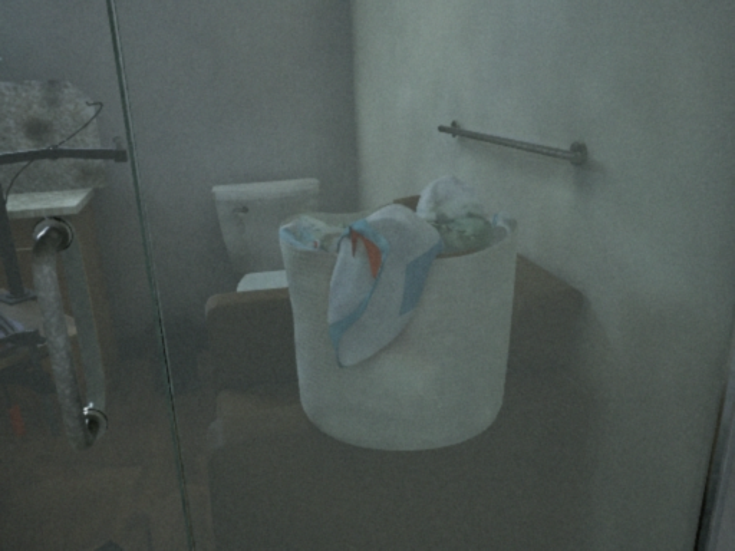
Where along the depth axis is the surface at [721, 436], counting from the camera?
1. 2598 millimeters 2. 4492 millimeters 3. 1502 millimeters 4. 869 millimeters
=> 4.
Please give distance of the surface at [725, 457] from the surface at [721, 436].
1. 16 millimeters 2. 33 millimeters 3. 70 millimeters
=> 2.
Calculate the distance from the surface at [168, 411] to the surface at [61, 393].
1. 69 millimeters 2. 22 millimeters 3. 122 millimeters 4. 39 millimeters
=> 3.
